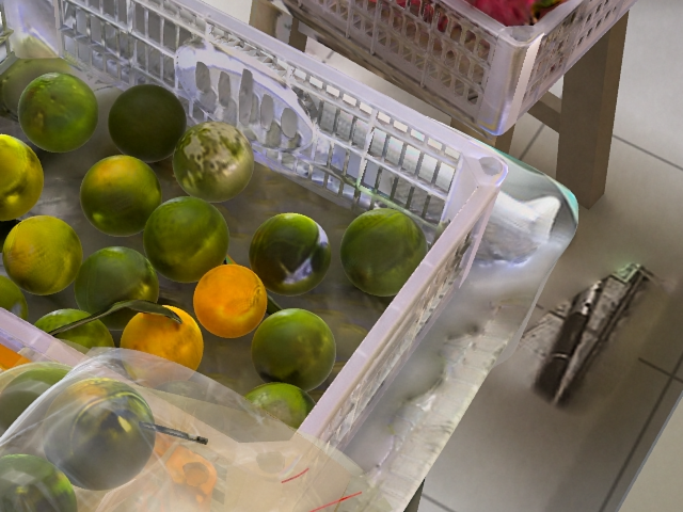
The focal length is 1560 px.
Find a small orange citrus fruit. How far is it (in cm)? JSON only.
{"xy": [225, 310], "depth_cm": 107.2}
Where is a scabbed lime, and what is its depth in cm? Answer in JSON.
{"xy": [205, 152], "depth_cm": 113.1}
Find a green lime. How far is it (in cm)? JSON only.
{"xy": [278, 353], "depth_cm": 104.7}
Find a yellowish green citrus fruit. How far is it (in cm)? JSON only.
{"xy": [132, 191], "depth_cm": 110.8}
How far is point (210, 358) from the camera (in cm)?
109.8
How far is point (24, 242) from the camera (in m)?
1.078
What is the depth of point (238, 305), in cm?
107.3
